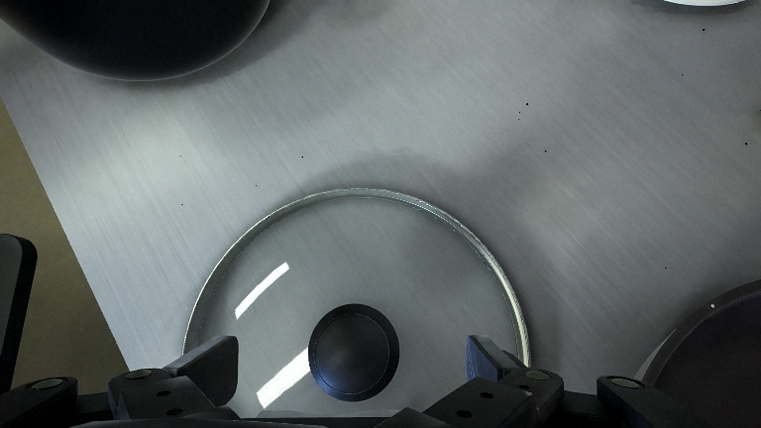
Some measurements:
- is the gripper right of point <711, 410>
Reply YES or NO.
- NO
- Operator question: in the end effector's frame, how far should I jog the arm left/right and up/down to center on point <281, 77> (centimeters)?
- left 8.3 centimeters, up 19.6 centimeters
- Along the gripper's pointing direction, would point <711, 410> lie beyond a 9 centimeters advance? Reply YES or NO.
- YES
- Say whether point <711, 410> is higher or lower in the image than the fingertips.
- lower
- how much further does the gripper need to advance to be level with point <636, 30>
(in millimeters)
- about 201 millimeters
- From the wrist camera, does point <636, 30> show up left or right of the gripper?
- right
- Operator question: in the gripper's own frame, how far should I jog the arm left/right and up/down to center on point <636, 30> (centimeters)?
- right 26.9 centimeters, up 25.2 centimeters
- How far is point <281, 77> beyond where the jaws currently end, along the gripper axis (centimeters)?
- about 18.4 centimeters
